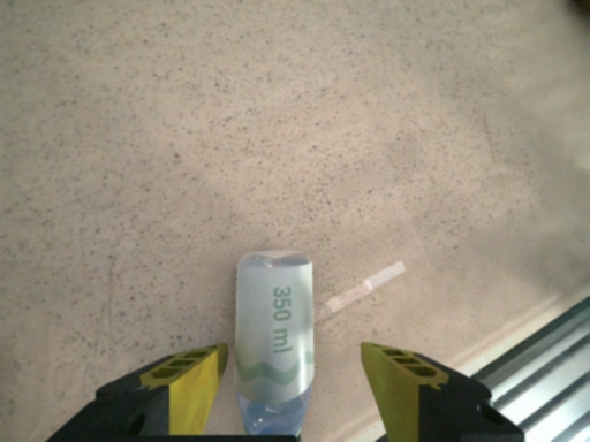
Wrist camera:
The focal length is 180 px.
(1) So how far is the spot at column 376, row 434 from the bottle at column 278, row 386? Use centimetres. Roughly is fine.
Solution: 14 cm
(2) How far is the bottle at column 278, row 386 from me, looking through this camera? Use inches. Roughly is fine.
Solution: 4 in
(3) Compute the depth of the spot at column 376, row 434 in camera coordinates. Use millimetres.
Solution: 161 mm
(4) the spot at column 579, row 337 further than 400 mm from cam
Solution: No
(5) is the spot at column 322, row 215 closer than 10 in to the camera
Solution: Yes
